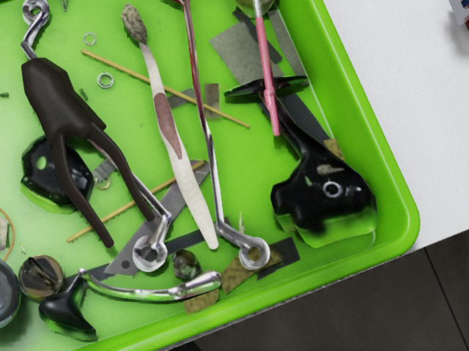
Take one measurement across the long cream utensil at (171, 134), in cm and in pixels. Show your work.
True size ≈ 18.4 cm
Edges: (126, 3), (210, 248)
Apparent size = √((210 − 126)² + (248 − 3)²) = 259 px
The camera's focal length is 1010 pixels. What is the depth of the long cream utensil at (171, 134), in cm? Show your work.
Distance from the camera = focal length × true size / apparent size = 1010 × 18.4 / 259 = 71.8 cm
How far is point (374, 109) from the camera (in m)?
0.753
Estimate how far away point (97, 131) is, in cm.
67.7
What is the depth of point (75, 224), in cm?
68.9
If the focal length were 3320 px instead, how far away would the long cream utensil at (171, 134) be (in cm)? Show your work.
Distance from the camera = focal length × true size / apparent size = 3320 × 18.4 / 259 = 235.9 cm
